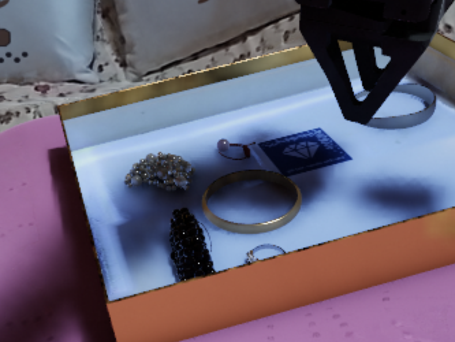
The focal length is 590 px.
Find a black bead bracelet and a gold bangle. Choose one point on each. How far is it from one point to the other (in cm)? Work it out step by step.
Black bead bracelet: at (191, 257), depth ~ 34.0 cm
Gold bangle: at (238, 227), depth ~ 37.1 cm
Difference across the image ~ 3.7 cm
Depth difference = 37.1 - 34.0 = 3.1 cm
Distance = sqrt(difference across the image**2 + depth difference**2) = sqrt(3.7**2 + 3.1**2) = 4.8 cm
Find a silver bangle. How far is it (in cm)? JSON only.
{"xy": [394, 122], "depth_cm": 43.8}
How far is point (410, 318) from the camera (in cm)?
30.5
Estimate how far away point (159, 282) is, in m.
0.351
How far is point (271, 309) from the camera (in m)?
0.317
